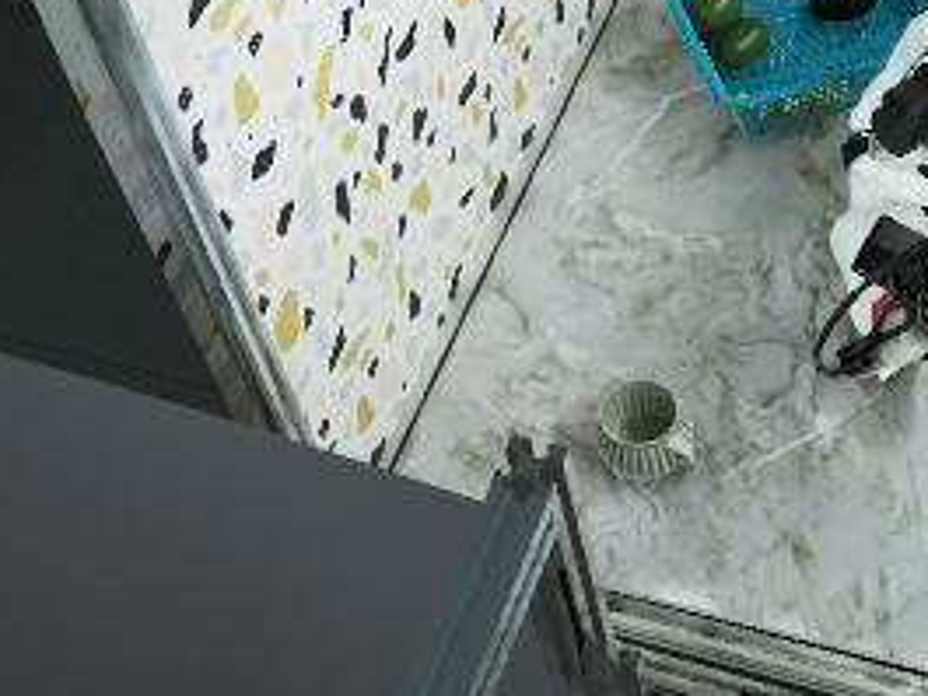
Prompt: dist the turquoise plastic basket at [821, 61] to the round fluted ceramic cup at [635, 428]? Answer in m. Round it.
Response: 0.6 m

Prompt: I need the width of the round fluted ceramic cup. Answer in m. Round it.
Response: 0.1 m

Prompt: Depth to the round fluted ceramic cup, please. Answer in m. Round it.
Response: 2.0 m

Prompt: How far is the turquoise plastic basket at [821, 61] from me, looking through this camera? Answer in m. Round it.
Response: 2.3 m

